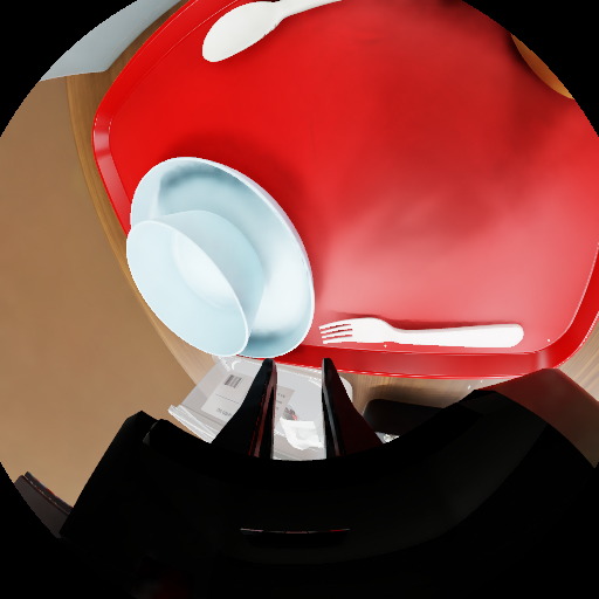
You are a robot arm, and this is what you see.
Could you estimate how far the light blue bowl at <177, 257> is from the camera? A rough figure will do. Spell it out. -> Nineteen centimetres
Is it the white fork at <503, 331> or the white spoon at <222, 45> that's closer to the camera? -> The white spoon
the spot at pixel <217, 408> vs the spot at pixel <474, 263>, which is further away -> The spot at pixel <217, 408>
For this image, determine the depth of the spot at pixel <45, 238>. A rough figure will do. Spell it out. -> Seventeen centimetres
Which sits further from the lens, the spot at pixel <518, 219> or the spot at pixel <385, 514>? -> The spot at pixel <518, 219>
